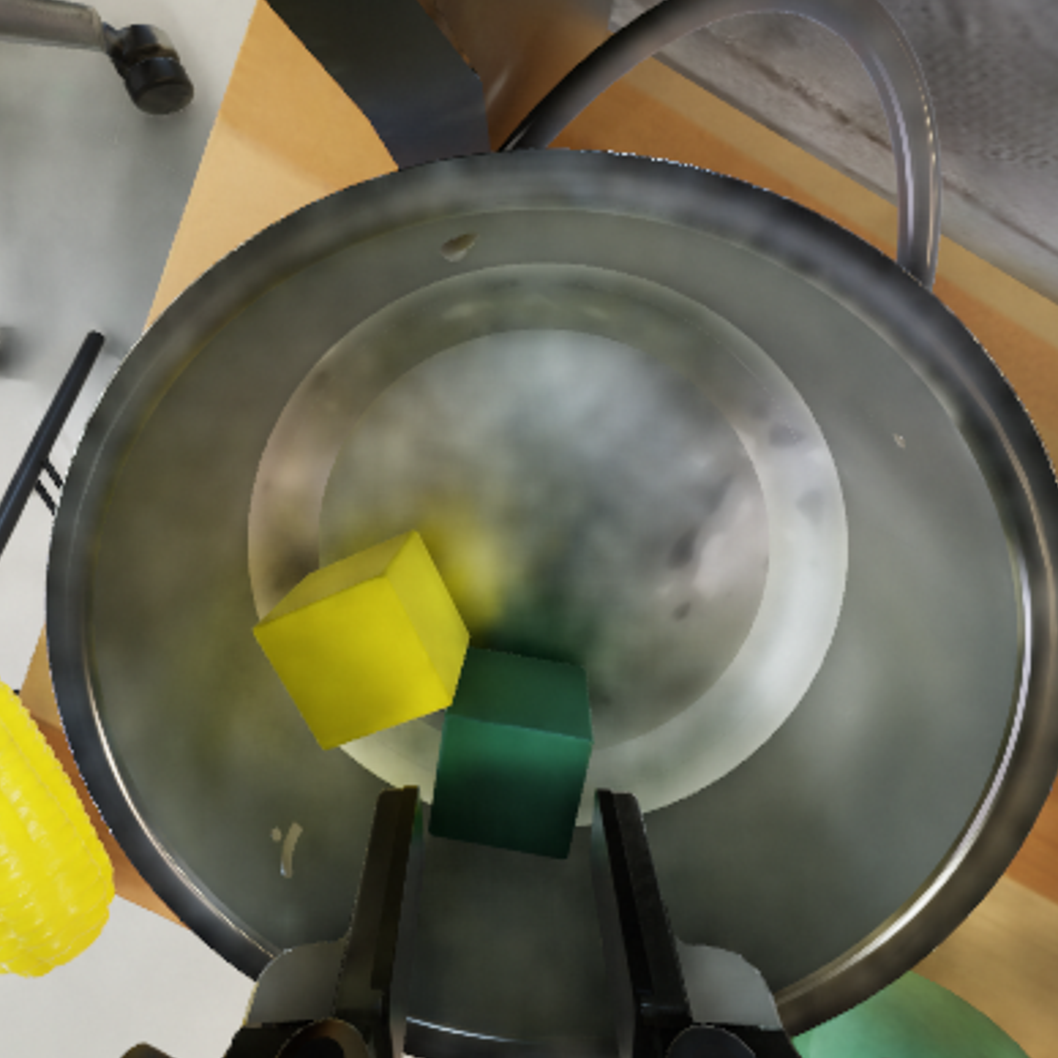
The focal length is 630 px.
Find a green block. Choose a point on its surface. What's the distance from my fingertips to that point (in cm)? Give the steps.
Where the fingertips would meet: pixel (509, 828), depth ≈ 12.1 cm
Green block: pixel (505, 773), depth ≈ 12.4 cm
Ahead = object depth - fingertip depth = 12.4 - 12.1 = 0.3 cm
Right of the fingertips ≈ -0.1 cm
Down from the fingertips ≈ -0.9 cm
Straight-line distance = √(ahead² + right² + down²) = √(0.3² + (-0.1)² + (-0.9)²) = 1.0 cm
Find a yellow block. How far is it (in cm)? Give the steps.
Position in the image: (342, 636)
Edge pixels: (283, 687), (452, 602)
Apparent size = √((452 - 283)² + (687 - 602)²) = 189 px
True size ≈ 3.8 cm
Depth = focal length · true size / apparent size = 630 · 3.8 / 189 = 12.7 cm
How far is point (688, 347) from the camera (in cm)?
12.7
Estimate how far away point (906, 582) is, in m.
0.10
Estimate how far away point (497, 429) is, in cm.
13.6
